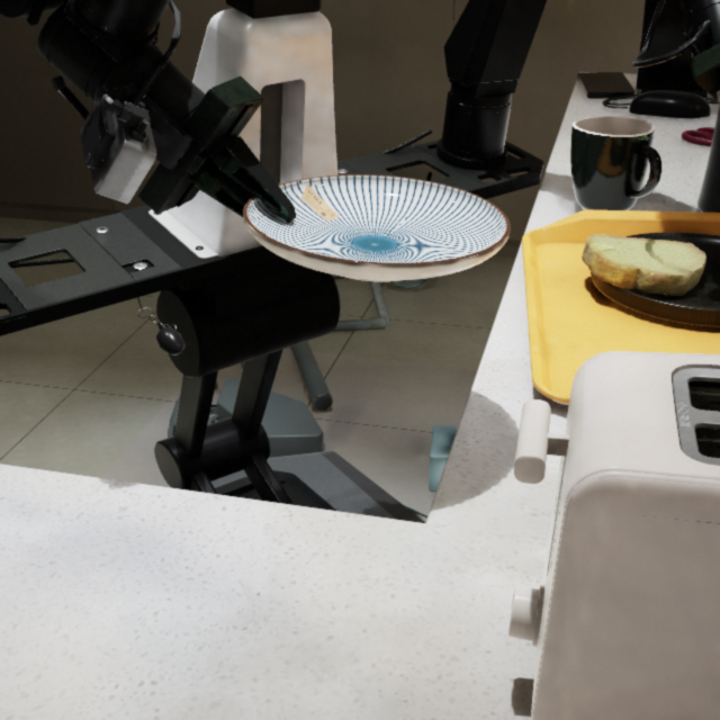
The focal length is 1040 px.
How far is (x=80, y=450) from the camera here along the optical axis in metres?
2.355

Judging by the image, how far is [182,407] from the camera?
1410 mm

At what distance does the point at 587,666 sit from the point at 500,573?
6.60 inches

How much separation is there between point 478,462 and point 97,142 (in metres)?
0.333

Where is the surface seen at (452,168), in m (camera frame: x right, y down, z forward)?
(0.116, -0.240, 1.300)

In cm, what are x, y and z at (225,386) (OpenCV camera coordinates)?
(-31.2, 6.1, 241.0)

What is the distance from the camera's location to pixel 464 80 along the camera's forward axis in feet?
4.081

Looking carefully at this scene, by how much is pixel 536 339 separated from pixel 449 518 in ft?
0.821

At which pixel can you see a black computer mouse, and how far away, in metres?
[650, 99], 1.605 metres

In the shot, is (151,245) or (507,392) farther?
(151,245)

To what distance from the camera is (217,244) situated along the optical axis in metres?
1.071

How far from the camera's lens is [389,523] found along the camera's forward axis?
66.2 centimetres

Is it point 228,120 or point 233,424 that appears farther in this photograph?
point 233,424

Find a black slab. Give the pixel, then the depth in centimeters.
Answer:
[617, 86], 176.6 centimeters

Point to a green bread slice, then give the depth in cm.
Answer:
[677,270], 94.8 cm

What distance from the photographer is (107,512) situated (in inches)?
26.64

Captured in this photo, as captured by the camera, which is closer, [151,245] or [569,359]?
[569,359]

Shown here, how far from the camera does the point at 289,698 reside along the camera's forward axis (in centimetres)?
52.8

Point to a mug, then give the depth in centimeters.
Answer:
(599,144), 114.1 centimeters

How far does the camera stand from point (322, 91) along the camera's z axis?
3.430ft

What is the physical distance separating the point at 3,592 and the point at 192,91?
35.4cm
